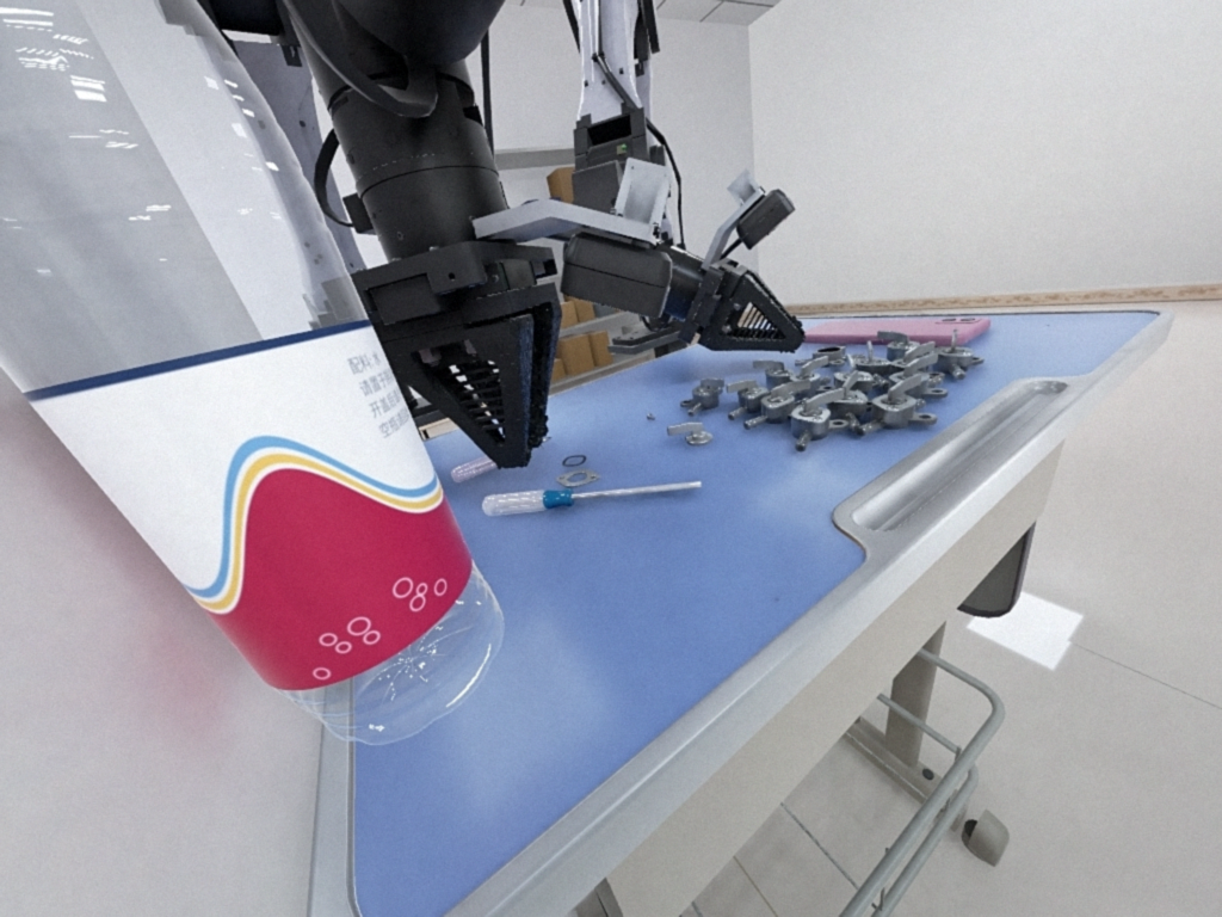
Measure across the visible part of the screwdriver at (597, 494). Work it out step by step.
Physical size ≈ 12.5 cm
Opposite edges: (482, 506), (700, 484)
Size in the image = √((700 - 482)² + (506 - 484)²) = 219 px
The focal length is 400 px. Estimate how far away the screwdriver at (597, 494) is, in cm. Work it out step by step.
Distance = focal length · physical size / size in the image = 400 · 12.5 / 219 = 22.8 cm
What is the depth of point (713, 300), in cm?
33.8
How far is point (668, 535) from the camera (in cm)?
19.0
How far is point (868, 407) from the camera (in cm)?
25.7
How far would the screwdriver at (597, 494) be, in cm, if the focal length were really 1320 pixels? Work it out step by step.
Distance = focal length · physical size / size in the image = 1320 · 12.5 / 219 = 75.3 cm
